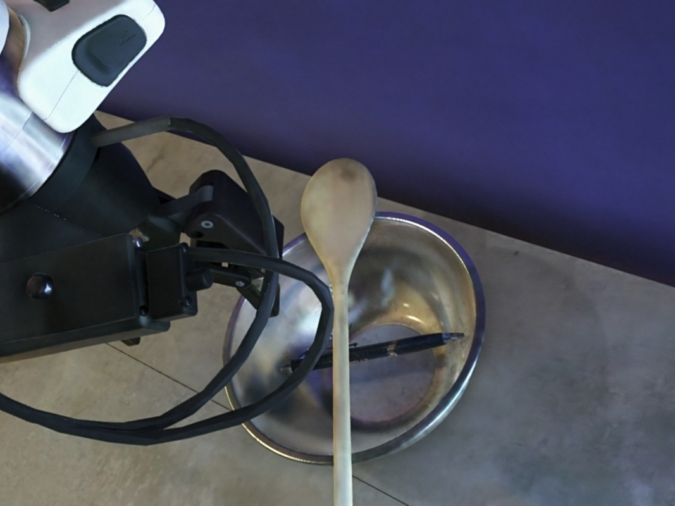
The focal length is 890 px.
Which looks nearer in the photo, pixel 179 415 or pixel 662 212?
pixel 179 415

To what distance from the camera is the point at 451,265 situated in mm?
645

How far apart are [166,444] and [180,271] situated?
0.451 meters

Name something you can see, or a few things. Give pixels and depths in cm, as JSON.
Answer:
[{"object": "wooden spoon", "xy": [343, 228], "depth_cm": 66.8}, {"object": "blue pen", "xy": [361, 351], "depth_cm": 65.5}]

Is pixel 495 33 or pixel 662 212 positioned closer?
pixel 495 33

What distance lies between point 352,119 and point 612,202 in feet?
0.714

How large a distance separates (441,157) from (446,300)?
11.6cm

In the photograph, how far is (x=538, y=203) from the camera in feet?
2.247

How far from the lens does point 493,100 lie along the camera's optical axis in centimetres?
59.2

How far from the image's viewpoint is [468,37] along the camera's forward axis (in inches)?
21.47

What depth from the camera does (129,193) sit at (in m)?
0.398

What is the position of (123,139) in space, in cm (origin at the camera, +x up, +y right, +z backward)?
(4.8, -9.0, -37.3)

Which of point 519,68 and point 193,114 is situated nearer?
point 519,68

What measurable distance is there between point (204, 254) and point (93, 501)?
0.483 metres

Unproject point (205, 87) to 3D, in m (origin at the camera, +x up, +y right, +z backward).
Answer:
(0.152, -0.121, -0.814)

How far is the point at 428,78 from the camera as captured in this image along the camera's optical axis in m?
0.609

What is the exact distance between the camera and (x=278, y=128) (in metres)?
0.811

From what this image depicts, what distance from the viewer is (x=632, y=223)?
0.639m
